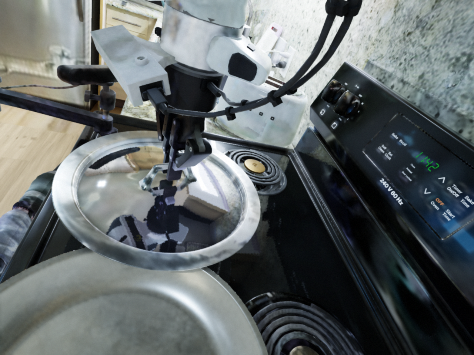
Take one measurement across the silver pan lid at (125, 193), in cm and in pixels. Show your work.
Actual span ≈ 29.7 cm
Endpoints: (55, 173), (255, 230)
Apparent span = √((255 - 55)² + (230 - 173)²) = 208 px
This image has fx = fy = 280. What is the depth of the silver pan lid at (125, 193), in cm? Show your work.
Depth = focal length · actual span / apparent span = 280 · 29.7 / 208 = 40.0 cm
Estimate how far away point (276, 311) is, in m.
0.41
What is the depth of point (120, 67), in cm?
25.0
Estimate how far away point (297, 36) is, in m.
1.15
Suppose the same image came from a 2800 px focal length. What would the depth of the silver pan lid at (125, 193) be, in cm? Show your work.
Depth = focal length · actual span / apparent span = 2800 · 29.7 / 208 = 399.8 cm
